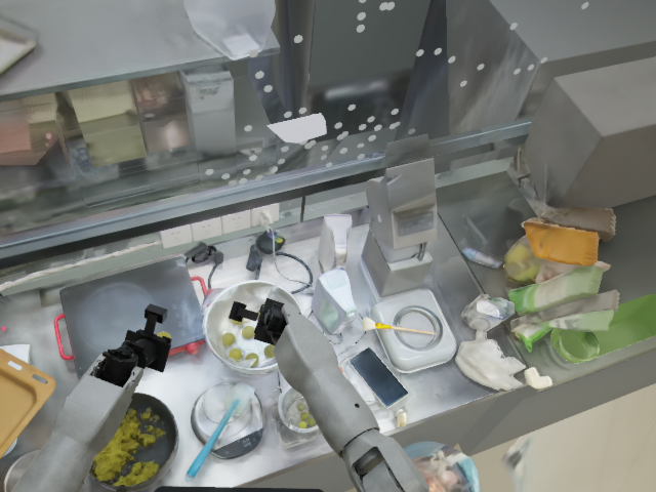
Q1. Distance from the kitchen scale near 231,438 to the green packet near 597,325 (centimeters)? Roughly is fine.
A1. 107 centimeters

Q2. How far is the green packet near 597,325 from me, looking through this camera (centimeters)? Roughly is fine.
A2. 177 centimeters

Q3. I want to know how far the orange packet near 558,256 is from the grey boxy stand near 391,232. I need it in centimeters. Roughly is fine.
A3. 55 centimeters

